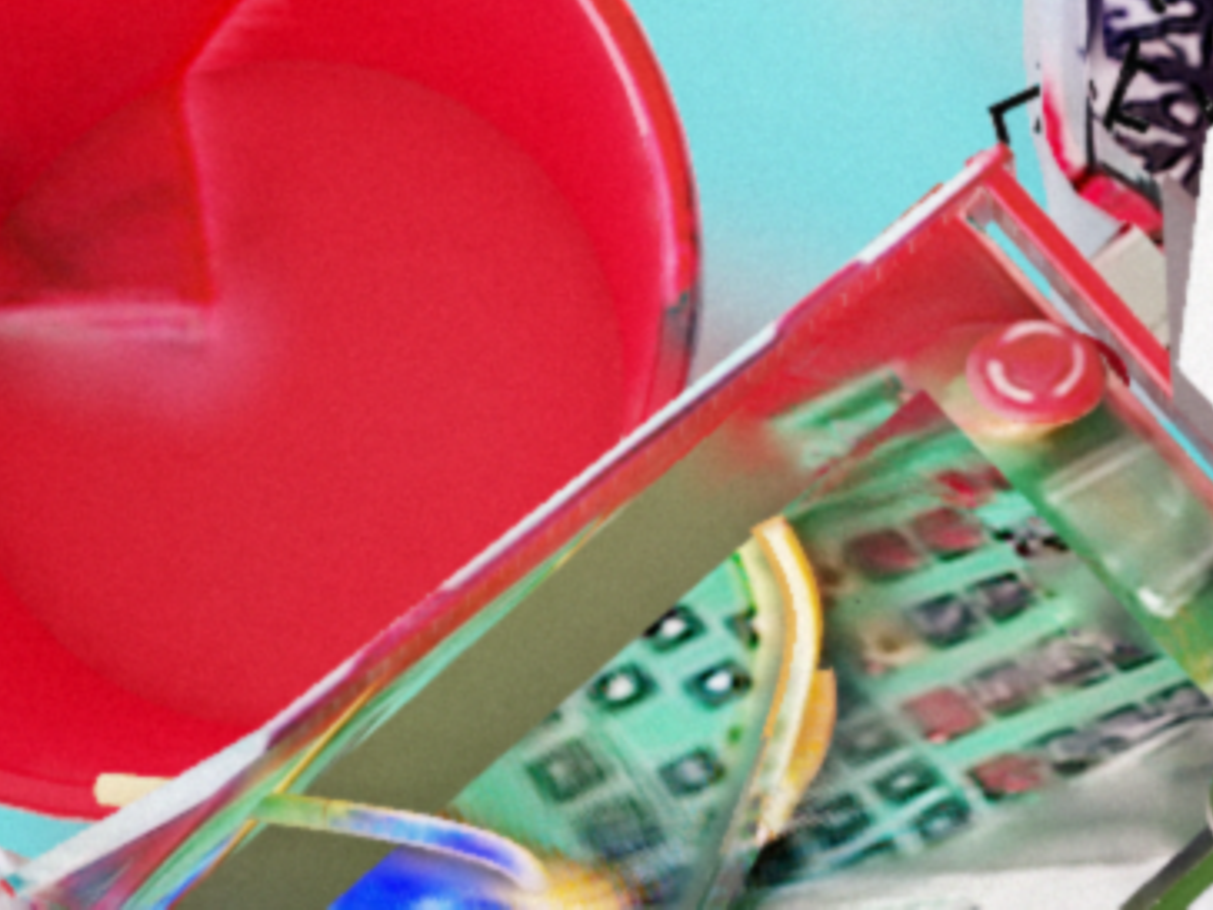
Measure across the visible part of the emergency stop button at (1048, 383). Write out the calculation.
Actual span ≈ 3.3 cm
Edge pixels: (1048, 320), (1048, 426)
Apparent span = 426 − 320 = 106 px
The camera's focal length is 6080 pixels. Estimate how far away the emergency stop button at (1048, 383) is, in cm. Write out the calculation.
Distance from the camera = focal length × actual span / apparent span = 6080 × 3.3 / 106 = 189.3 cm
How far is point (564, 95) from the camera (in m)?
2.553
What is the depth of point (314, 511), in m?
2.705
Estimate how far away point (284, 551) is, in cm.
270.3
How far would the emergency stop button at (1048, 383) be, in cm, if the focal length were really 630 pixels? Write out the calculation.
Distance from the camera = focal length × actual span / apparent span = 630 × 3.3 / 106 = 19.6 cm
